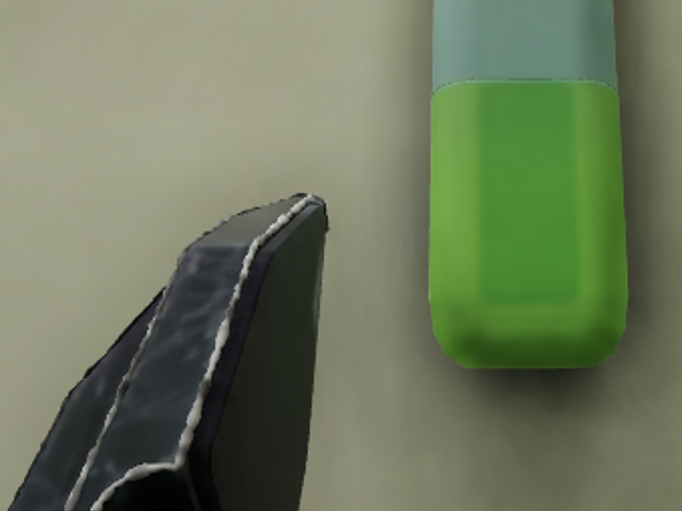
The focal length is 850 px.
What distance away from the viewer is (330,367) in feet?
0.411

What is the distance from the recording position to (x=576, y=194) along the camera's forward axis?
10.8 cm

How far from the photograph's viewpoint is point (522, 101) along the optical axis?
112mm

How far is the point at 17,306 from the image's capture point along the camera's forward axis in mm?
135

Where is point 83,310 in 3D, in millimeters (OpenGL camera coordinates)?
(-36, -8, -133)

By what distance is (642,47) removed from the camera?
0.413ft

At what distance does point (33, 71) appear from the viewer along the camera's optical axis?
0.466ft

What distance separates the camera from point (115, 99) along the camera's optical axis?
13.9 cm

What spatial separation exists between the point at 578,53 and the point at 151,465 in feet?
0.262

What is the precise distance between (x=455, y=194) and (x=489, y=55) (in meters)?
0.020

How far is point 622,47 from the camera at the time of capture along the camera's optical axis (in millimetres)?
126

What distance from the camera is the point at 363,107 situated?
0.432 ft

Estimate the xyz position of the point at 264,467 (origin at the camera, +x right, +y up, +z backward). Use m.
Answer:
(-0.006, -0.018, -0.076)

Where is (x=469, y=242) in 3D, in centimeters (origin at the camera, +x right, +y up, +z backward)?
(1.7, 0.2, -10.9)
